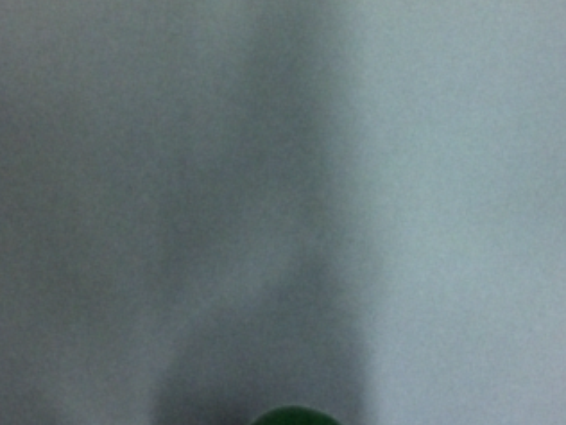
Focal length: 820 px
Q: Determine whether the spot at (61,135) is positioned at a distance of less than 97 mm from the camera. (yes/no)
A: no
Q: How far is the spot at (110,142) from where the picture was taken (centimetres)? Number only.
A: 14.0
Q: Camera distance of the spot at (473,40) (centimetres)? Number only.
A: 20.0
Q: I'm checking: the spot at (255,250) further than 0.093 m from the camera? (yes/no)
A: yes
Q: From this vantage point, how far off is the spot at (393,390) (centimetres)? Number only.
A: 22.1
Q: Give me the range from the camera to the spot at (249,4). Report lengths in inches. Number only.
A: 5.9
